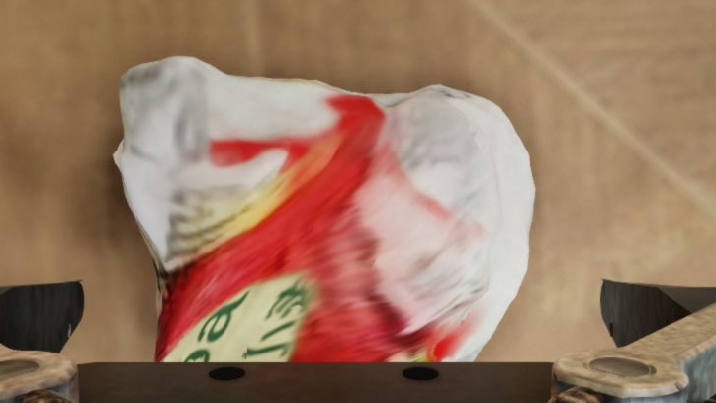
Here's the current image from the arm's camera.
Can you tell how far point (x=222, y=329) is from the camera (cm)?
16.2 centimetres.
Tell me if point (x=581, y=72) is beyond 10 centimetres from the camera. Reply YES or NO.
YES.
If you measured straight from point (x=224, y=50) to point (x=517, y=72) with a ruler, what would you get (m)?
0.066 metres.
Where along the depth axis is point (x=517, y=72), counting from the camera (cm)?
19.8 centimetres.
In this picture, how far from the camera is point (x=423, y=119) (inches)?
6.7 inches.
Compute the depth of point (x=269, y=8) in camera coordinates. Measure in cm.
19.6 centimetres.
